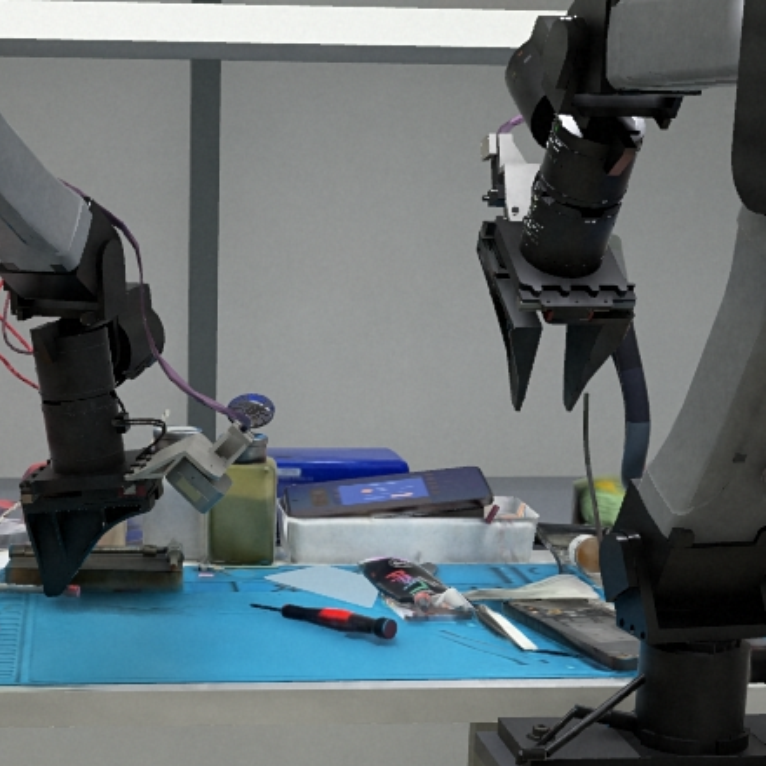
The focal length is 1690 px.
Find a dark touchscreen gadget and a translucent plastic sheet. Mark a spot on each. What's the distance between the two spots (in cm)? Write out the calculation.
Dark touchscreen gadget: pixel (430, 498), depth: about 146.5 cm
Translucent plastic sheet: pixel (343, 580), depth: about 139.3 cm
Offset across the image: about 10.7 cm
Depth offset = 146.5 - 139.3 = 7.2 cm
Distance = sqrt(offset across the image^2 + depth offset^2) = sqrt(10.7^2 + 7.2^2) = 12.9 cm
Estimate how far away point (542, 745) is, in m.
0.958
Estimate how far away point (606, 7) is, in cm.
98.8
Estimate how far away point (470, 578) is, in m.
1.414
